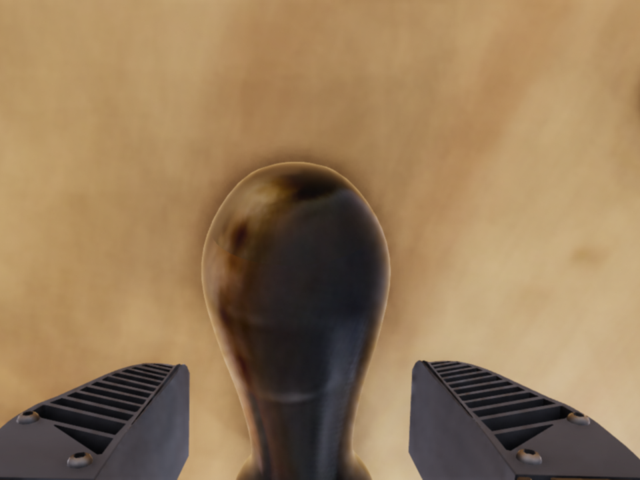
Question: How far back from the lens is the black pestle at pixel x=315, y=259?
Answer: 121 mm.

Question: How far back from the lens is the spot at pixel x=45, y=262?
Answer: 169 mm.

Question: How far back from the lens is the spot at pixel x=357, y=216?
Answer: 129 mm.

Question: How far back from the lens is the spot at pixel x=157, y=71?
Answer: 144 mm.

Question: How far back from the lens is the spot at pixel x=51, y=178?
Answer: 156 mm.

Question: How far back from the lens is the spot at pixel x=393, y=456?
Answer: 214 mm.

